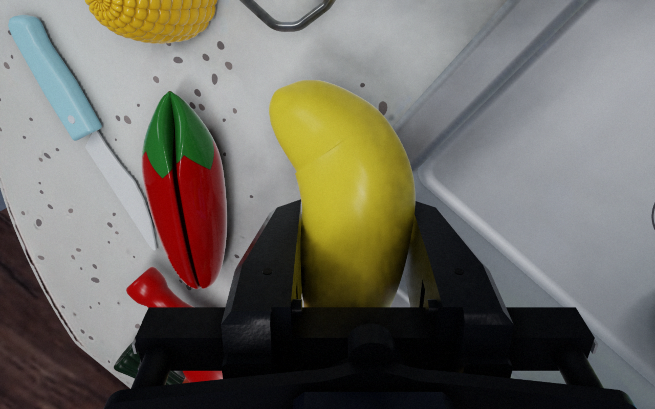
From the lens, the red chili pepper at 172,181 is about 18.7 centimeters away.
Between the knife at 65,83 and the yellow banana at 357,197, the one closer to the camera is the yellow banana.
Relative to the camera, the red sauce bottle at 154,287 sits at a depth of 23.0 centimeters.
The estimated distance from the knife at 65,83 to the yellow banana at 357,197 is 15.1 centimeters.
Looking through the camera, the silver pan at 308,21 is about 14.9 centimeters away.
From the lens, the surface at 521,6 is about 14.7 centimeters away.
